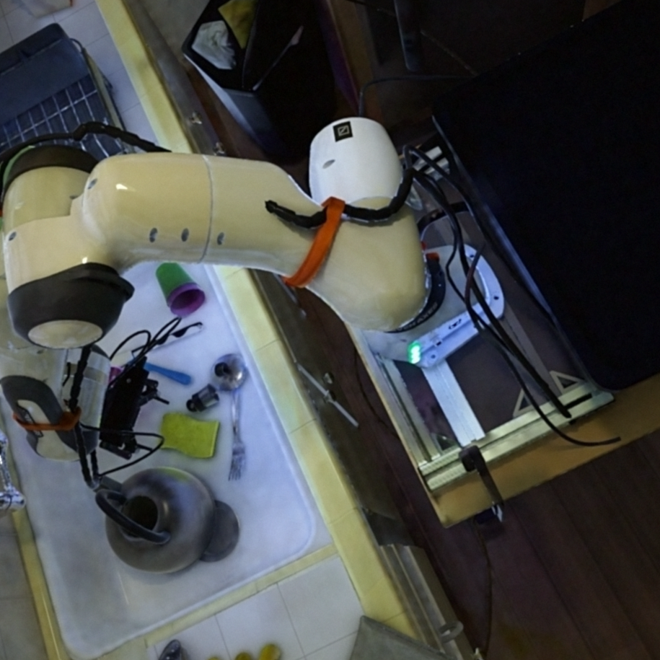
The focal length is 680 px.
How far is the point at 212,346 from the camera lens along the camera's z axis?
139.1 cm

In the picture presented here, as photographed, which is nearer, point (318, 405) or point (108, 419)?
point (108, 419)

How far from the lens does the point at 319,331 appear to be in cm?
214.9

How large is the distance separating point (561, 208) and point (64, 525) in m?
1.015

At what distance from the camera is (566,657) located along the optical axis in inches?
67.94

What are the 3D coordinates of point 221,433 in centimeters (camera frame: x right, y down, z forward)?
(-21.5, 20.5, 133.1)

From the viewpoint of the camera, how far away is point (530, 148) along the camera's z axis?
3.203 feet

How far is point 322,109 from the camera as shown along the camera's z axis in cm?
231.2

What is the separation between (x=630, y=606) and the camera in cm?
173.1

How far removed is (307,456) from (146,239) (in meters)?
0.562

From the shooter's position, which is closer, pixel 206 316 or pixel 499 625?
pixel 206 316

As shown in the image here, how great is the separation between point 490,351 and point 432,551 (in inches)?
38.92

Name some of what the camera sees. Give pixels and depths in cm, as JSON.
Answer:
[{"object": "steel kettle", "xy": [151, 537], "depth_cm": 109.3}, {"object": "waste bin", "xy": [242, 23], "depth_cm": 190.4}, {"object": "yellow sponge", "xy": [194, 436], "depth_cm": 131.7}]

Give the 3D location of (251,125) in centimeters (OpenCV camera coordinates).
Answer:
(-24.8, -64.4, 213.8)

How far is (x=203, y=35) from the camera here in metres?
1.926

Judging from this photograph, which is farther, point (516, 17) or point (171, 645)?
point (516, 17)

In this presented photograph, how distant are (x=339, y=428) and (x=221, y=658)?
55.3cm

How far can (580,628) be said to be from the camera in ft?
5.706
